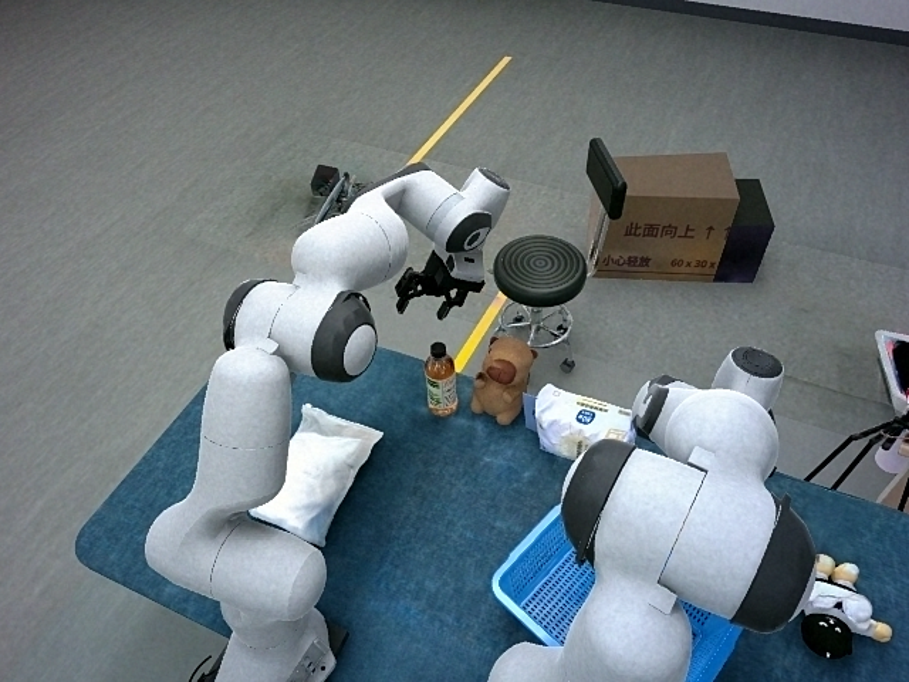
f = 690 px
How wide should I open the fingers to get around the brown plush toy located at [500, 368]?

0.10 m.

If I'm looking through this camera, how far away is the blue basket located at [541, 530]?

1.22 m.

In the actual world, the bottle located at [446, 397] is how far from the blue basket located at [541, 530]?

0.36 m.

